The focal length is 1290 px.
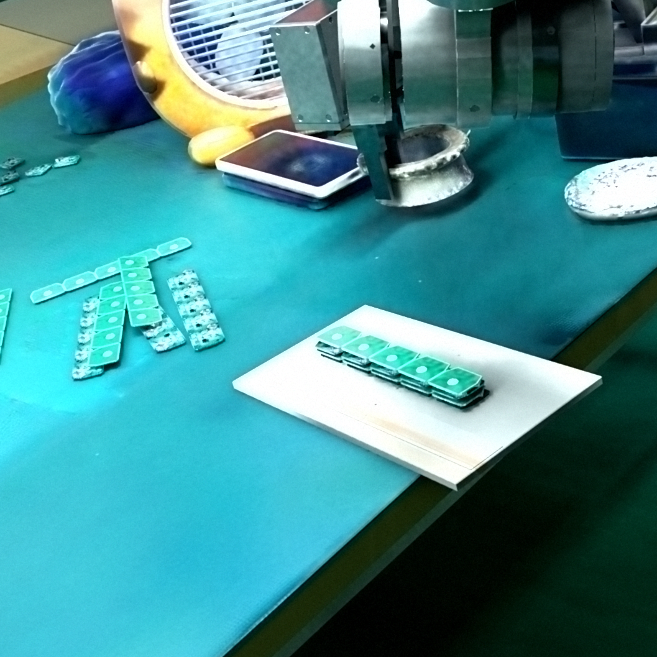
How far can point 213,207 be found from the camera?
1.209 metres

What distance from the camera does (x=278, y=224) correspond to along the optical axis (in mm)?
1136

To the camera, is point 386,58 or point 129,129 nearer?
point 386,58

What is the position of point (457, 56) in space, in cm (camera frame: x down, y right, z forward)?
(-14.0, 6.6, 66.4)

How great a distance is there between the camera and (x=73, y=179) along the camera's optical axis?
4.518ft

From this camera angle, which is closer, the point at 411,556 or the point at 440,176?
the point at 440,176

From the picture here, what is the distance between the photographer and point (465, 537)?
1886 mm

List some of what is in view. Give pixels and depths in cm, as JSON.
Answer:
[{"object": "green board", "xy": [196, 322], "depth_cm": 99.2}, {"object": "orange fan", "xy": [172, 79], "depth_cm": 126.6}]

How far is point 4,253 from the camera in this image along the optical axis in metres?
1.230

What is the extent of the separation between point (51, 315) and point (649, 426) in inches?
47.63

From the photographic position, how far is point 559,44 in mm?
665

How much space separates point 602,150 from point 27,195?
61.9cm

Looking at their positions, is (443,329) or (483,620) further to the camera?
(483,620)

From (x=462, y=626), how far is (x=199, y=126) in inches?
31.47

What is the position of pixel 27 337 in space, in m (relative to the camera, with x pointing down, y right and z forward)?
(0.007, -0.244, 1.048)

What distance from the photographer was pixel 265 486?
0.778 m

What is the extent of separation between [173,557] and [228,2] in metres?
0.671

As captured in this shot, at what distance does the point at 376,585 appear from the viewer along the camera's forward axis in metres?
1.839
